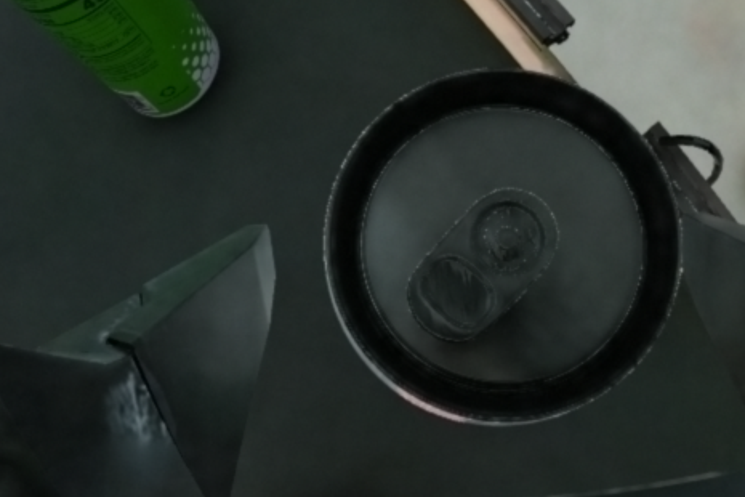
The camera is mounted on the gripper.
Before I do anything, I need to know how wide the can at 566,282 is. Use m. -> ~0.054 m
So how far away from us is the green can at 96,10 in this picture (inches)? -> ~6.6 in
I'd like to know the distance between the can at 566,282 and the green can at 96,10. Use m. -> ~0.175 m
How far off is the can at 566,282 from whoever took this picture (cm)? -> ~8.6 cm
